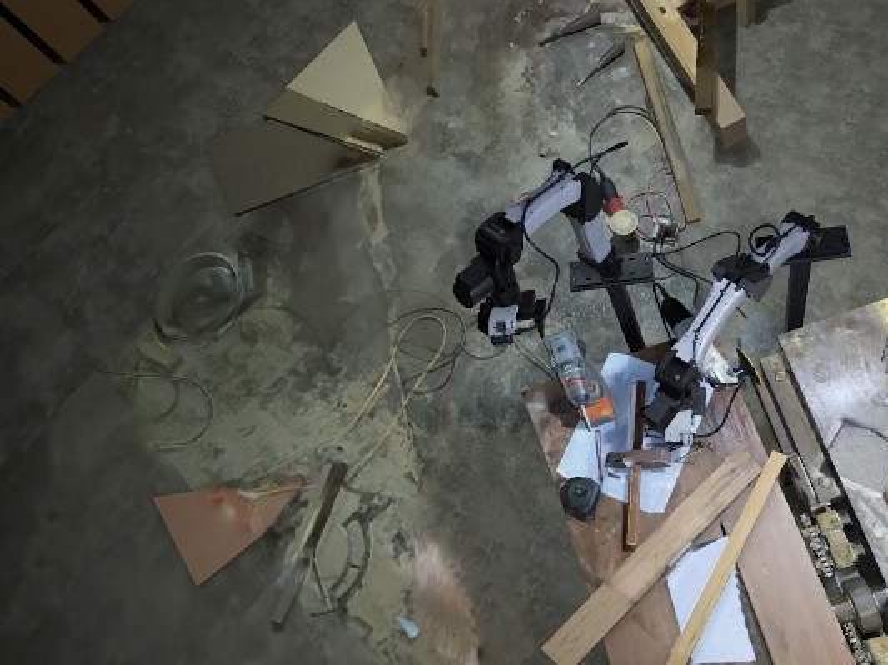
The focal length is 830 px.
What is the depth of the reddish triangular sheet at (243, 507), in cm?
316.2
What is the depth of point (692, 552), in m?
1.776
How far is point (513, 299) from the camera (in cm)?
163.3
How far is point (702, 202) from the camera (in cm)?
305.2
